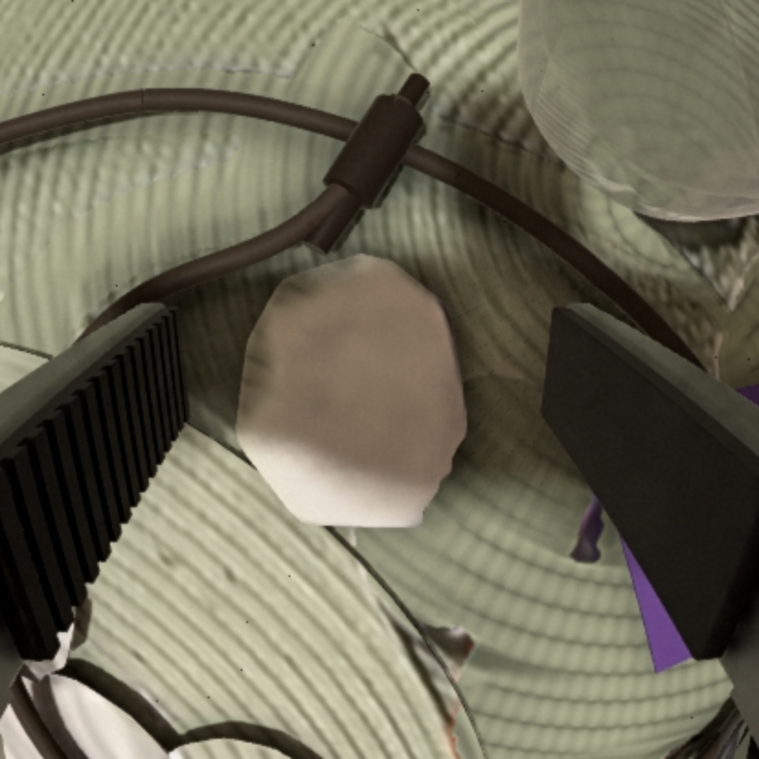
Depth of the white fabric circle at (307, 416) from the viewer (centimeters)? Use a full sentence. The white fabric circle at (307, 416) has a depth from the camera of 12.1 centimeters.
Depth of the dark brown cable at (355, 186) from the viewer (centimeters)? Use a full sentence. The dark brown cable at (355, 186) has a depth from the camera of 11.0 centimeters.
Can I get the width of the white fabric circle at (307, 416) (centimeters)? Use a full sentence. The white fabric circle at (307, 416) is approximately 4.5 centimeters in width.
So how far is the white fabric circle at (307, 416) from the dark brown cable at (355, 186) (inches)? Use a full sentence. As the crow flies, the white fabric circle at (307, 416) to the dark brown cable at (355, 186) is 1.8 inches.
